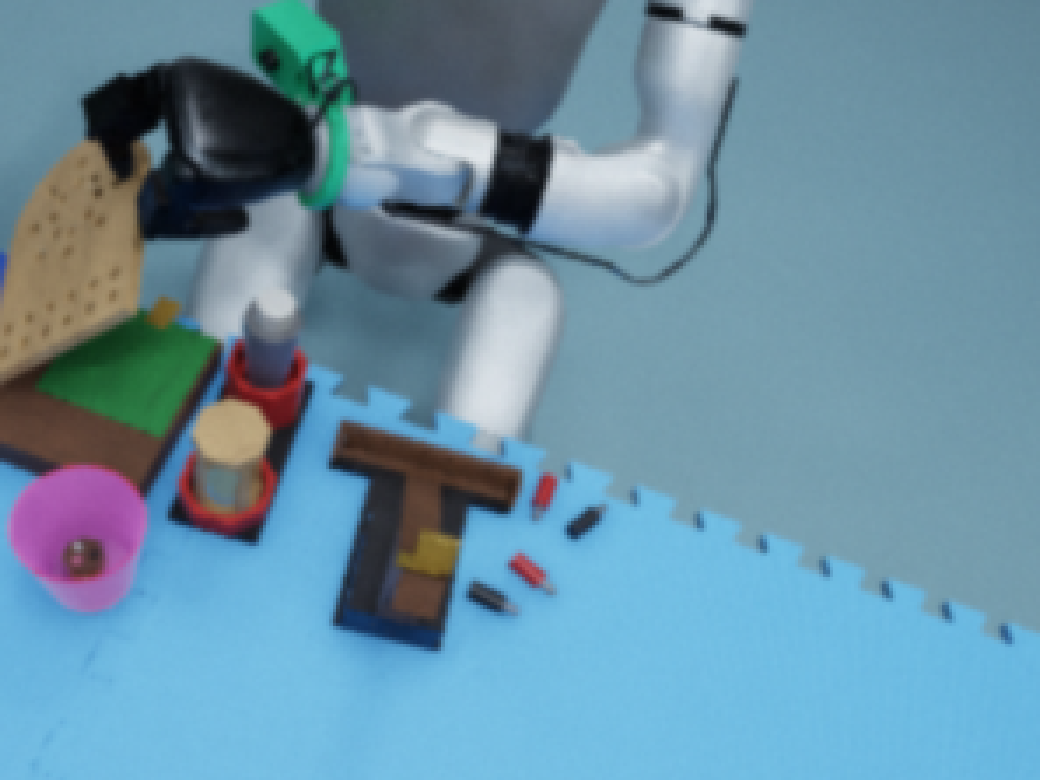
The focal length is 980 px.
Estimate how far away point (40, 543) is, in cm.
60.4
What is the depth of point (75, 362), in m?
0.67
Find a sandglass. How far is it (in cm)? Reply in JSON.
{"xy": [229, 484], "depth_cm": 64.6}
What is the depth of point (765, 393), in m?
1.35
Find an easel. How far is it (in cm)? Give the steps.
Location: (397, 470)
Opposite edges: (379, 635), (433, 444)
Apparent size = sqrt((433 - 379)**2 + (635 - 444)**2) = 198 px
Actual size ~ 14.7 cm
Distance from the camera = focal length * actual size / apparent size = 980 * 14.7 / 198 = 72.8 cm
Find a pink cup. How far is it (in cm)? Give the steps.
Location: (50, 512)
Opposite edges: (35, 482), (132, 580)
Apparent size = sqrt((132 - 35)**2 + (580 - 482)**2) = 138 px
Actual size ~ 8.1 cm
Distance from the camera = focal length * actual size / apparent size = 980 * 8.1 / 138 = 57.5 cm
